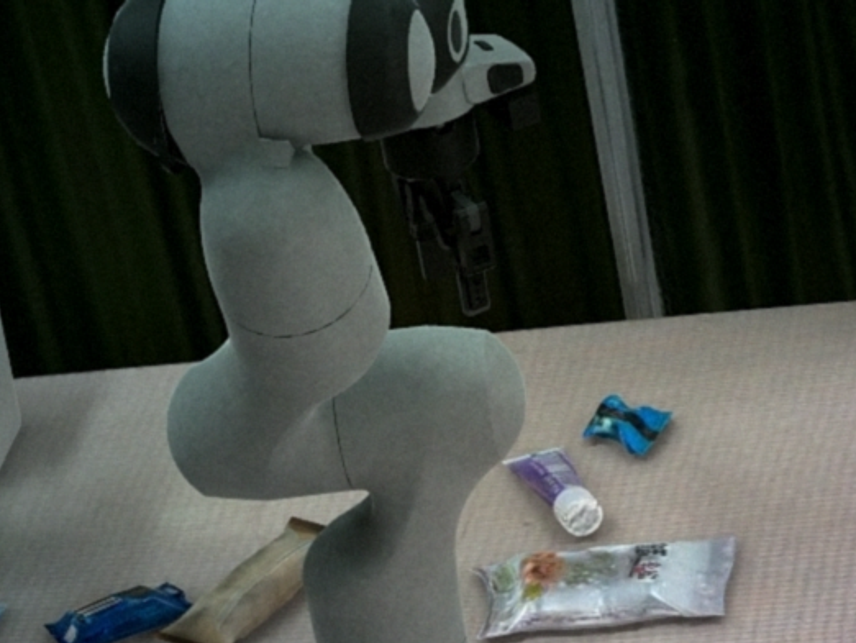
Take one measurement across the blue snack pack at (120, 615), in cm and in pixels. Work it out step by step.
Actual span ~ 11.4 cm
Endpoints: (54, 638), (185, 593)
Apparent span = sqrt((185 - 54)**2 + (638 - 593)**2) = 139 px
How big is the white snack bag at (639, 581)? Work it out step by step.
Actual span ~ 19.4 cm
Endpoints: (488, 597), (729, 573)
Apparent span = sqrt((729 - 488)**2 + (597 - 573)**2) = 242 px
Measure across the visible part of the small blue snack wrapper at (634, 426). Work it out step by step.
Actual span ~ 6.0 cm
Endpoints: (595, 413), (659, 435)
Apparent span = sqrt((659 - 595)**2 + (435 - 413)**2) = 68 px
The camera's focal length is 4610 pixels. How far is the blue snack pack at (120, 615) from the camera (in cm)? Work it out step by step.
Distance from the camera = focal length * actual span / apparent span = 4610 * 11.4 / 139 = 378.1 cm
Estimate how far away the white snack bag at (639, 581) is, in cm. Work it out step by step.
Distance from the camera = focal length * actual span / apparent span = 4610 * 19.4 / 242 = 369.6 cm
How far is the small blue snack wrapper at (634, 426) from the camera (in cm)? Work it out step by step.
Distance from the camera = focal length * actual span / apparent span = 4610 * 6.0 / 68 = 406.8 cm
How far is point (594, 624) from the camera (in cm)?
362.2
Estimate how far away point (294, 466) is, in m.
3.235
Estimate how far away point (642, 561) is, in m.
3.658
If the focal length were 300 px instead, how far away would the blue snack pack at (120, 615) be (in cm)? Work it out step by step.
Distance from the camera = focal length * actual span / apparent span = 300 * 11.4 / 139 = 24.6 cm
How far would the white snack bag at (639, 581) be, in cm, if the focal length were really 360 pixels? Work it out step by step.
Distance from the camera = focal length * actual span / apparent span = 360 * 19.4 / 242 = 28.9 cm
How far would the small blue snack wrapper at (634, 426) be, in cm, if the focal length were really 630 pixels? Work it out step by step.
Distance from the camera = focal length * actual span / apparent span = 630 * 6.0 / 68 = 55.6 cm
